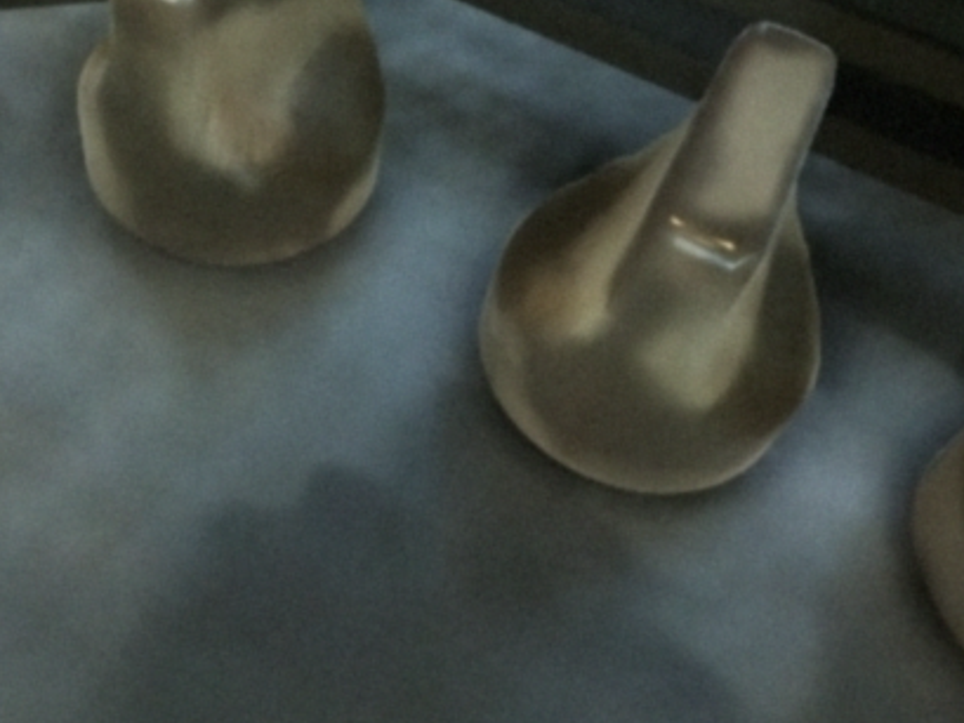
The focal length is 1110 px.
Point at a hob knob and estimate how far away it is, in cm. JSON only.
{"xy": [639, 307], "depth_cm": 11.8}
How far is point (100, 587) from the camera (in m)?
0.129
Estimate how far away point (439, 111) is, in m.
0.182
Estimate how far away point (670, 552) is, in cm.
14.1
